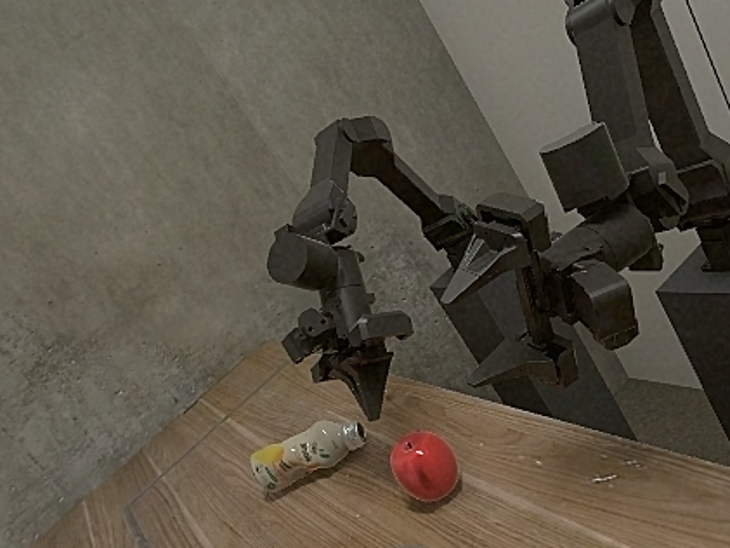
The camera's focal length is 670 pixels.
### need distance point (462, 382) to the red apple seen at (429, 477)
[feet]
4 feet

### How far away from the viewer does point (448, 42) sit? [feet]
6 feet

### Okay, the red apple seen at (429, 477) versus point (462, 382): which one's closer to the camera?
the red apple seen at (429, 477)

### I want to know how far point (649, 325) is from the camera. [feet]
6 feet

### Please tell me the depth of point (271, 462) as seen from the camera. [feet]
3 feet

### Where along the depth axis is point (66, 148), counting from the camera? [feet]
5 feet

